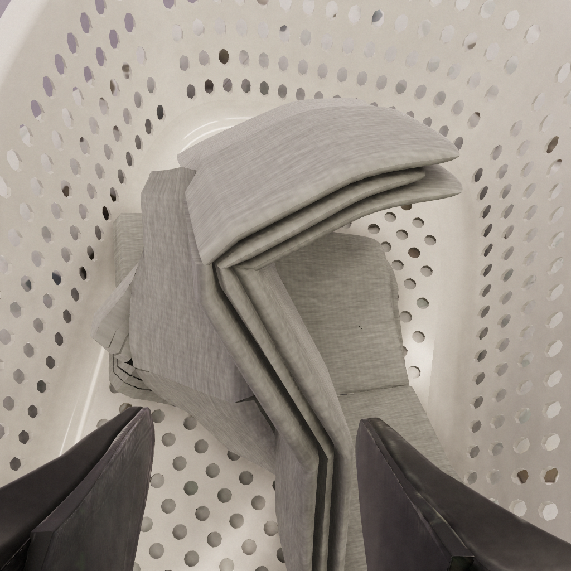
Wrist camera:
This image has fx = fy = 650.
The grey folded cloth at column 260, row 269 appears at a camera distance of 14.7 centimeters.
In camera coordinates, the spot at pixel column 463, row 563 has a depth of 7.7 centimeters.
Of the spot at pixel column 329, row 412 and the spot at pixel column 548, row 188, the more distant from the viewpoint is the spot at pixel column 548, row 188.
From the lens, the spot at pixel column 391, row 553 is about 11.0 centimeters away.
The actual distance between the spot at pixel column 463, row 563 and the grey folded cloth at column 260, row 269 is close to 8.3 centimeters.
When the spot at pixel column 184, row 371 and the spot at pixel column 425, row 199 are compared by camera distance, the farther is the spot at pixel column 184, row 371.
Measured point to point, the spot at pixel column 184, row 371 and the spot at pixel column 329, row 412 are 6.6 centimeters apart.
